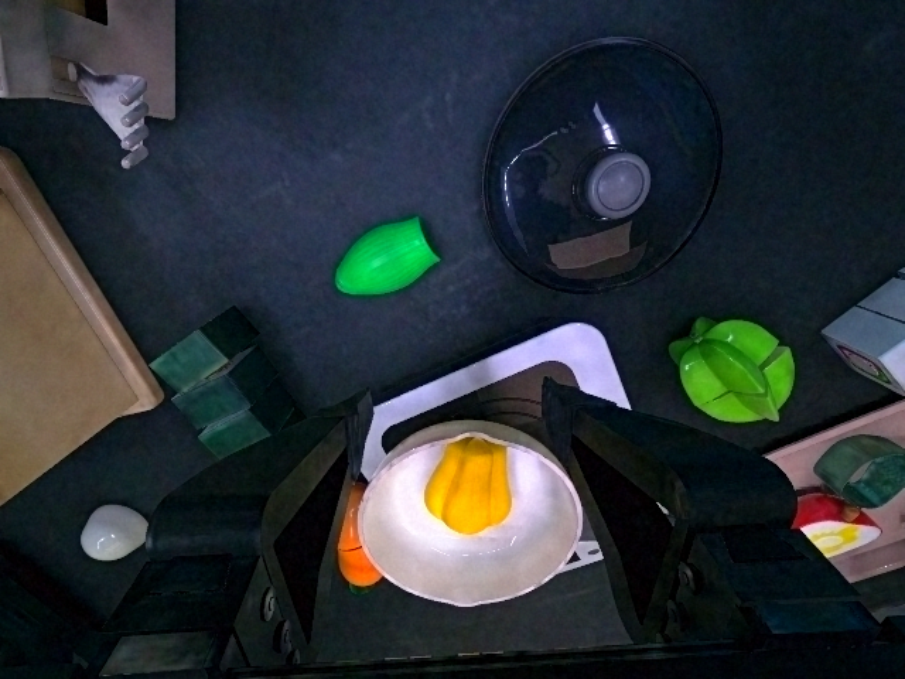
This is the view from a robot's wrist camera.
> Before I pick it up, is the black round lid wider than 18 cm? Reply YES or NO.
NO
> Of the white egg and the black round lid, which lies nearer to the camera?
The black round lid
